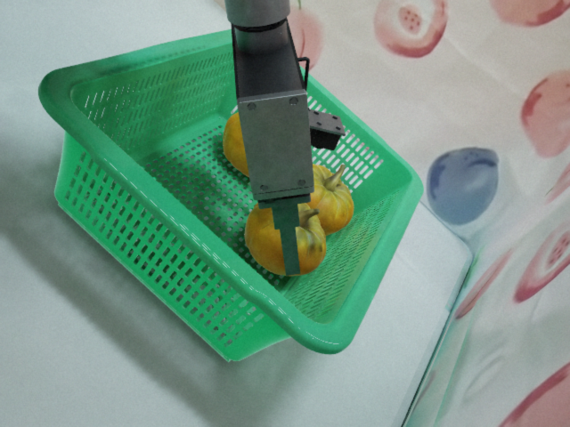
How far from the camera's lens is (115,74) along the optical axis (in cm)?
41.8

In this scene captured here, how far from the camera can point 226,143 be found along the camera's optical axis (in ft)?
1.953

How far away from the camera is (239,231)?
1.787ft

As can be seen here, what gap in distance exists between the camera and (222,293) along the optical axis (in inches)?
15.45

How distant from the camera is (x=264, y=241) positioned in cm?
49.8

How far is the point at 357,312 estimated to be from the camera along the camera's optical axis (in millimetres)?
398

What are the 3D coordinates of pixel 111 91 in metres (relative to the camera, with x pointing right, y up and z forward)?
(-0.127, 0.090, 0.428)

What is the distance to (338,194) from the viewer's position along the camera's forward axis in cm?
60.1

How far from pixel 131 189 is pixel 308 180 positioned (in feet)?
0.381

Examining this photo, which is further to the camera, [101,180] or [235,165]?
[235,165]

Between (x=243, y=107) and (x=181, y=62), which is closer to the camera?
(x=243, y=107)

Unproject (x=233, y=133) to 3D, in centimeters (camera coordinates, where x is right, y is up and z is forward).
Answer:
(-5.1, 8.0, 58.4)

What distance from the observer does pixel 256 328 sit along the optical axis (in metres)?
0.395

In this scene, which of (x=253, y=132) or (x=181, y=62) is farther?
(x=181, y=62)

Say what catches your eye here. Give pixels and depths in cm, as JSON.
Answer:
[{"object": "green plastic basket", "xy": [157, 118], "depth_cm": 52.7}]

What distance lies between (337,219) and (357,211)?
0.064 metres

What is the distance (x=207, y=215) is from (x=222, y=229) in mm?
18

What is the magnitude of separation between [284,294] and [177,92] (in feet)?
0.682
